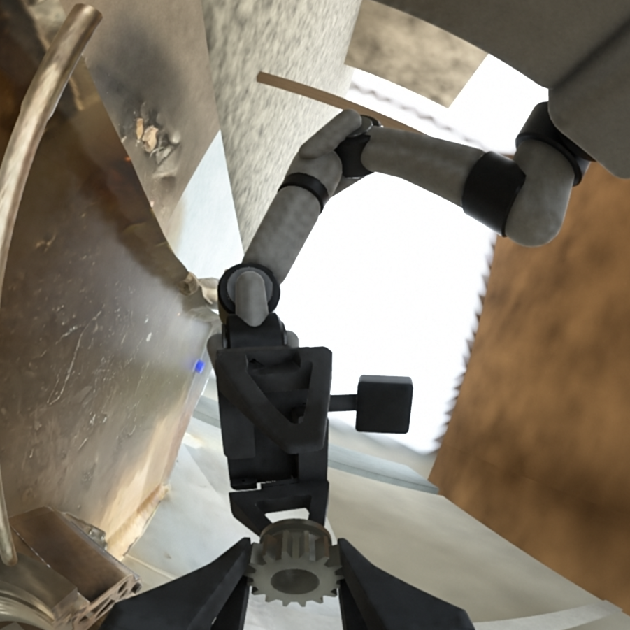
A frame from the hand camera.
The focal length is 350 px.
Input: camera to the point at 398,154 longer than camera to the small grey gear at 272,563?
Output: Yes
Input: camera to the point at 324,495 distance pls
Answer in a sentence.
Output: I'd say 203mm.
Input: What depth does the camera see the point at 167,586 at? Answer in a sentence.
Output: It's 65mm away.
